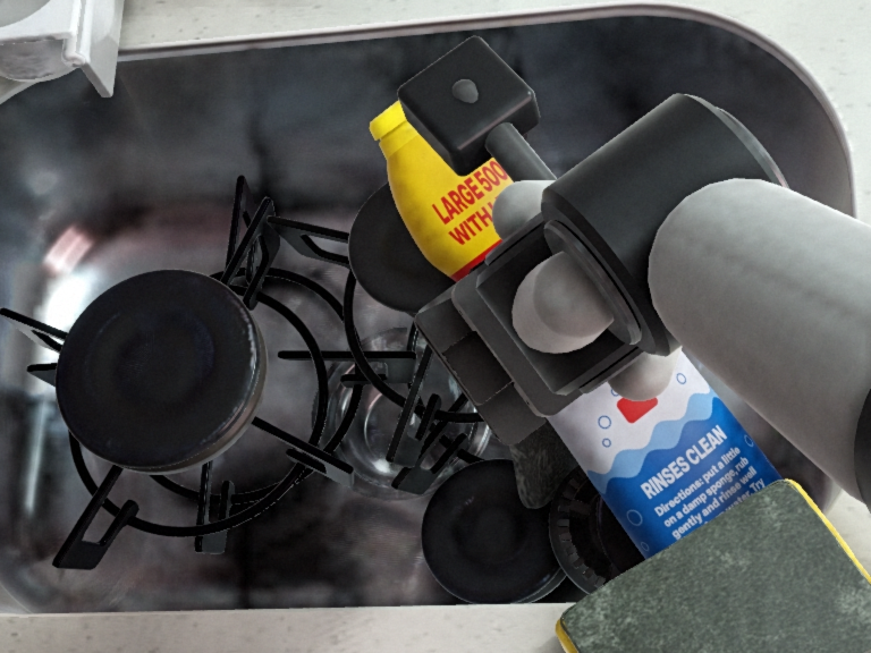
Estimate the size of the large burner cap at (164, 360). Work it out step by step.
True span ≈ 10.1 cm
Edges: (81, 444), (234, 292)
Span in the image = √((234 - 81)² + (444 - 292)²) = 216 px
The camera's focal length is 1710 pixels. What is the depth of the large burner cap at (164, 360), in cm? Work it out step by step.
Distance from the camera = focal length · true span / span in the image = 1710 · 10.1 / 216 = 80.0 cm
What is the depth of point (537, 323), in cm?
53.2
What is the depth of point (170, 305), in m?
0.82
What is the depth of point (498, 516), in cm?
82.9
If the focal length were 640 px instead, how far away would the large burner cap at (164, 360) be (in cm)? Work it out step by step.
Distance from the camera = focal length · true span / span in the image = 640 · 10.1 / 216 = 29.9 cm
